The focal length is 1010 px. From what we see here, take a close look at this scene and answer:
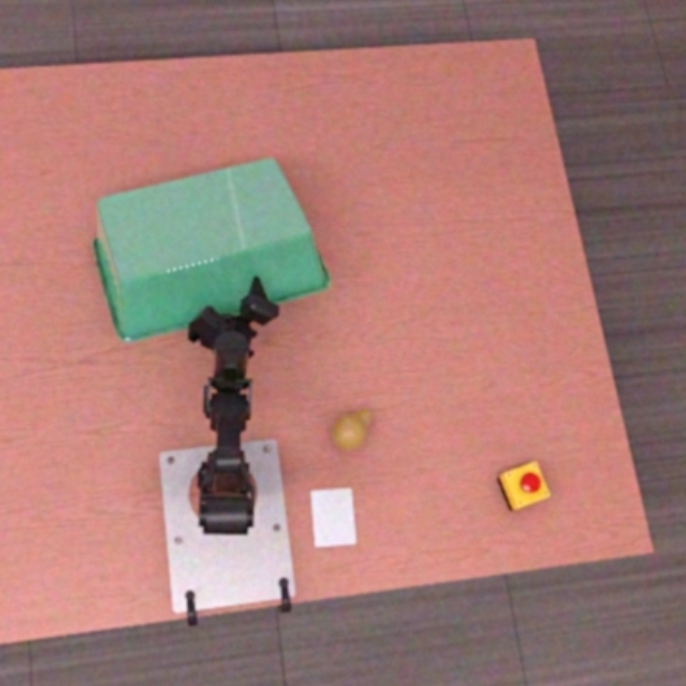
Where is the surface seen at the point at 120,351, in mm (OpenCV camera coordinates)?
(-427, 16, 1938)

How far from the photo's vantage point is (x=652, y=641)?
8.708 feet

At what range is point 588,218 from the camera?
2.993 metres

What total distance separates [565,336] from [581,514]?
35.8 cm

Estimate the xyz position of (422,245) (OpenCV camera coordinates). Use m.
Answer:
(0.165, -0.200, 2.084)

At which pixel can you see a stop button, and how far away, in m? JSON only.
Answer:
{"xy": [531, 480], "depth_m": 1.881}

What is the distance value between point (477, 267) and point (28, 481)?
0.972 metres

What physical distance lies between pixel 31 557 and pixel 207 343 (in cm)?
49.0

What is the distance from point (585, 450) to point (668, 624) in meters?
0.926

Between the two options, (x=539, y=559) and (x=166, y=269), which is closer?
(x=166, y=269)

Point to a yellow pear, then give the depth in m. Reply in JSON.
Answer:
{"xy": [348, 427], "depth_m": 1.887}

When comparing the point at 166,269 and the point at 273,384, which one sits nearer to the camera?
the point at 166,269

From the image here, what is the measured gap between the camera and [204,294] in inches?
71.34

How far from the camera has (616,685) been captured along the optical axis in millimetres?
2611

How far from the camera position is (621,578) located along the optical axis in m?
2.692

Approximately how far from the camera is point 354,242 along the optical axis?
206.7 centimetres

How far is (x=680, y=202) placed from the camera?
9.999 feet

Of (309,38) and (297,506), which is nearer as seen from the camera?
(297,506)

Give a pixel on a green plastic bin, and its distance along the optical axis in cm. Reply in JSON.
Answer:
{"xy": [241, 213], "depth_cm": 185.1}

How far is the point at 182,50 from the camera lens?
117.43 inches
